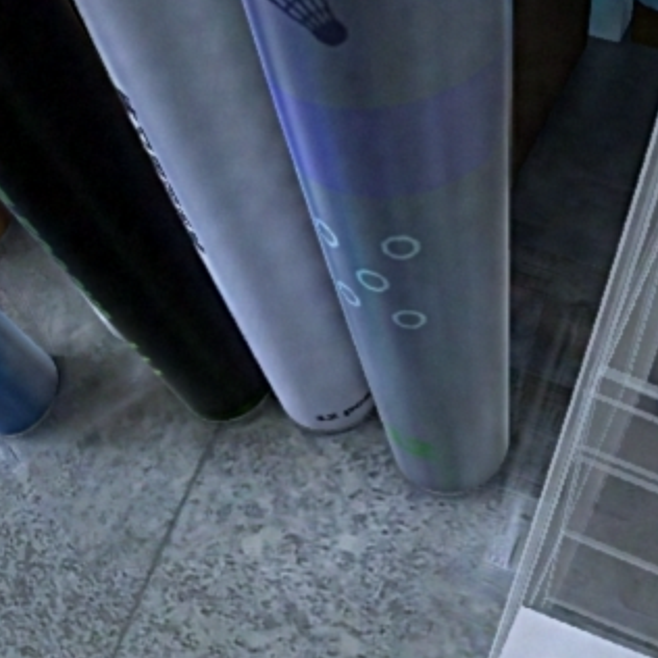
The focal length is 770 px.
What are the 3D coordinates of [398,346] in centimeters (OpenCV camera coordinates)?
(2.6, 0.7, 28.9)

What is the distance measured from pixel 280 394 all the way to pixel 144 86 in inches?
9.10

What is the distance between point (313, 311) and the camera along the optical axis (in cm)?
35.6

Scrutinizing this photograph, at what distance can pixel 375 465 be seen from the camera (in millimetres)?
440

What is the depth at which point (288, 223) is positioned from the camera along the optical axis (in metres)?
0.305

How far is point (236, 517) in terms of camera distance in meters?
0.442

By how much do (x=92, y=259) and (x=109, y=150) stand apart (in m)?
0.053

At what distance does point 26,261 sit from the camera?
0.597 metres

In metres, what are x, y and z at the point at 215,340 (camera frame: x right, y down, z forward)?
(-0.061, 0.005, 0.412)

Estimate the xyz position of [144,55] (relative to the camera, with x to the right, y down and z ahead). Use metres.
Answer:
(-0.059, -0.085, 0.227)

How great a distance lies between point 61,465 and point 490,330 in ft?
1.050

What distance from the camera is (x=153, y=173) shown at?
1.082 feet

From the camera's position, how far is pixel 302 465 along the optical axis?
17.72 inches

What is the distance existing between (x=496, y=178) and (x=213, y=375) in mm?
241

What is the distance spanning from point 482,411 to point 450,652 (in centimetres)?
13.5

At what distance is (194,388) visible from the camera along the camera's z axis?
437mm

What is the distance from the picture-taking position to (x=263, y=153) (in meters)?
0.272

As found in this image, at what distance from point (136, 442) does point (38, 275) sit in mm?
186
